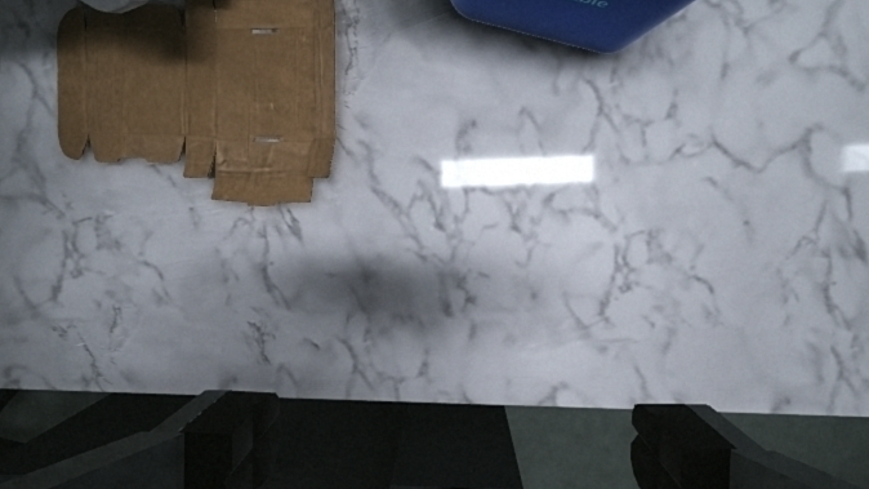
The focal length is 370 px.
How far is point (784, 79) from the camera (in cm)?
36.2
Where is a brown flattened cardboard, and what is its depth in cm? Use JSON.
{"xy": [188, 75], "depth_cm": 36.4}
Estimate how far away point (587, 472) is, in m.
1.142
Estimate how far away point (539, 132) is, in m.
0.367
